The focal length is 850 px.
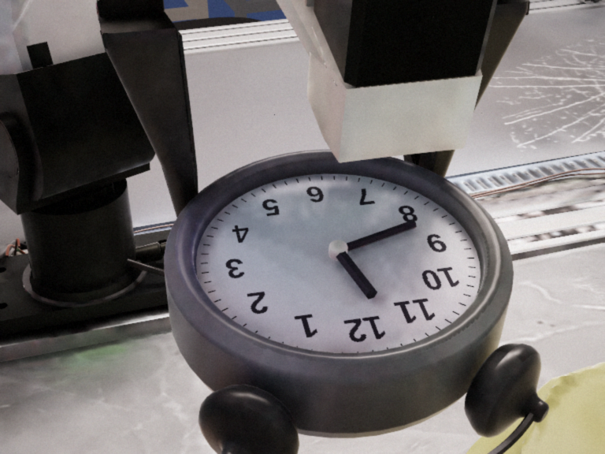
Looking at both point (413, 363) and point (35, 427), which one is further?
point (35, 427)

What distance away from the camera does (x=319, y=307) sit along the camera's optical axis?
0.239 meters

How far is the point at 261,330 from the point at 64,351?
293 millimetres

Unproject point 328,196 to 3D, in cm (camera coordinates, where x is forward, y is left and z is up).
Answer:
(27.9, -0.8, 1.0)

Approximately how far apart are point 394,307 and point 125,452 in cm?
23.1

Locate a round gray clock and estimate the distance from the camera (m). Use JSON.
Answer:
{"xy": [388, 248], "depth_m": 0.259}

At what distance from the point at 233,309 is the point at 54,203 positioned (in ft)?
0.874

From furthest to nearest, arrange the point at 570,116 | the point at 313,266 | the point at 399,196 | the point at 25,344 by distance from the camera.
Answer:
the point at 570,116 > the point at 25,344 > the point at 399,196 > the point at 313,266

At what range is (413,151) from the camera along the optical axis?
0.624ft

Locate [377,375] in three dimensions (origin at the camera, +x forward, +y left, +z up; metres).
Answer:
(0.215, -0.019, -0.038)

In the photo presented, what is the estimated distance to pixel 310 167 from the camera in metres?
0.287

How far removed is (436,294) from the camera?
24.4cm

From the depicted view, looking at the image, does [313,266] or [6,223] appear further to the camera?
[6,223]

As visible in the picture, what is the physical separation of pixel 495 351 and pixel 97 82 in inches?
10.80

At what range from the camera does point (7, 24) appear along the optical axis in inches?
16.03

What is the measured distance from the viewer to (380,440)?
424 millimetres

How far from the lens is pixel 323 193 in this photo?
280 millimetres

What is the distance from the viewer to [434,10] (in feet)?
0.536
